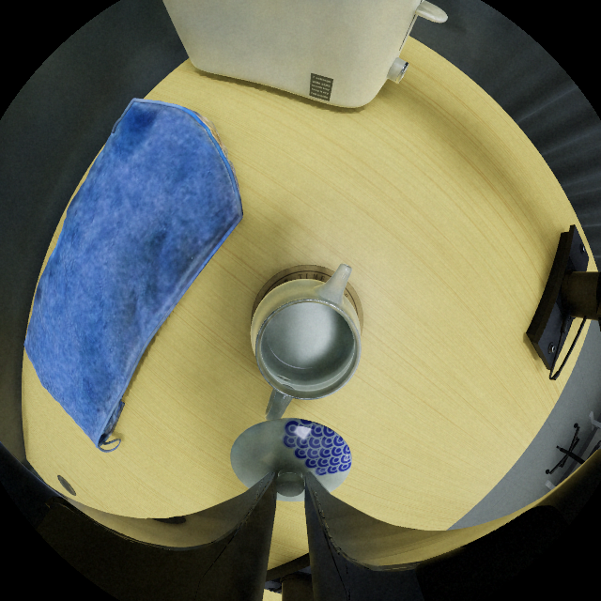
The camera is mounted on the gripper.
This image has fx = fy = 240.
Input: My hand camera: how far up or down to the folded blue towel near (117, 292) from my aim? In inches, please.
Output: up by 2.4 inches
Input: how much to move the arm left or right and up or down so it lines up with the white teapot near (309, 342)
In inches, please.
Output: right by 0.5 inches and up by 0.6 inches
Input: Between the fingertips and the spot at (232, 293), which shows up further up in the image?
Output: the spot at (232, 293)
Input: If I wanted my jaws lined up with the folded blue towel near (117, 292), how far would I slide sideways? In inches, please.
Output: left by 6.6 inches
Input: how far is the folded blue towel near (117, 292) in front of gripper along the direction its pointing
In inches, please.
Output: 4.3 inches
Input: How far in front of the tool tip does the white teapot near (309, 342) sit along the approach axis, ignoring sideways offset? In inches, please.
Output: 4.5 inches
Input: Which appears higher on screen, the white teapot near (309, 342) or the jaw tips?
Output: the white teapot near (309, 342)
